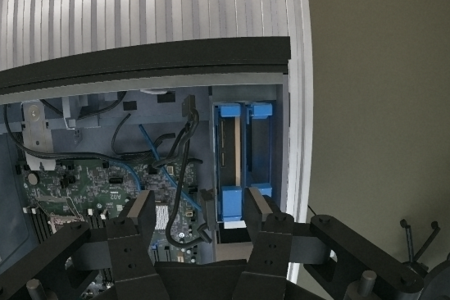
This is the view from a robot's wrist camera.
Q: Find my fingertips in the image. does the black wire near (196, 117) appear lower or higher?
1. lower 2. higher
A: 2.
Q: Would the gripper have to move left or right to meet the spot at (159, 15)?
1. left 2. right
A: 1.
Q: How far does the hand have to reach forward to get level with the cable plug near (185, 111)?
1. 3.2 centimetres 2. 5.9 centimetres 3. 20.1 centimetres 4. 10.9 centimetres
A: 2.
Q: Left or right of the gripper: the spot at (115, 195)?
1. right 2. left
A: 2.
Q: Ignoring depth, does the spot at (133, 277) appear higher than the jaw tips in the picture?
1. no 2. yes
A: 1.
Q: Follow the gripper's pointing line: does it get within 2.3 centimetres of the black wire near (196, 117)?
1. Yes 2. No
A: 2.
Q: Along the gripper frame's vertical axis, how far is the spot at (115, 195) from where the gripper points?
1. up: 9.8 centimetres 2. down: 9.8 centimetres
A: 2.
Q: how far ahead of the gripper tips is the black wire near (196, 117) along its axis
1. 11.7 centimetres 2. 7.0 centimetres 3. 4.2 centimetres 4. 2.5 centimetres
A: 3.
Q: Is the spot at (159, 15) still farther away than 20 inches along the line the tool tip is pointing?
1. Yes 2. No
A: 2.
